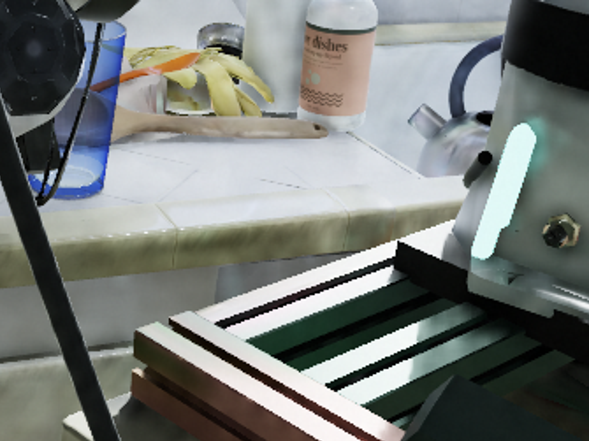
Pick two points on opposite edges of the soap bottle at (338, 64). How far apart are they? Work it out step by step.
Real span: about 6.5 cm
Edges: (302, 61), (370, 67)
Apparent span = sqrt((370 - 302)^2 + (67 - 61)^2) = 68 px
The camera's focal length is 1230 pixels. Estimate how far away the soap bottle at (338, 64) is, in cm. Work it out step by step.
Depth = focal length * real span / apparent span = 1230 * 6.5 / 68 = 117.6 cm
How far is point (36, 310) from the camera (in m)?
0.989
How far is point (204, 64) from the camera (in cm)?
119.8
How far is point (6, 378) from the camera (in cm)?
98.0
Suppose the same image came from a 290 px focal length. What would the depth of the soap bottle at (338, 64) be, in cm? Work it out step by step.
Depth = focal length * real span / apparent span = 290 * 6.5 / 68 = 27.7 cm
